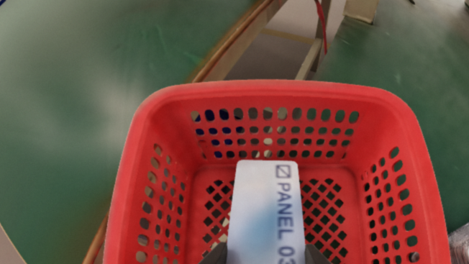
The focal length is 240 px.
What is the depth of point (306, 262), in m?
0.098
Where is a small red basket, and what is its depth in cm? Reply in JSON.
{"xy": [372, 131], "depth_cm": 13.8}
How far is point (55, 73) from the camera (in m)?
0.242
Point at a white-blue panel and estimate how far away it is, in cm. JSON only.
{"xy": [270, 242], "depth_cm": 10.9}
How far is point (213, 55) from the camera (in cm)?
23.4
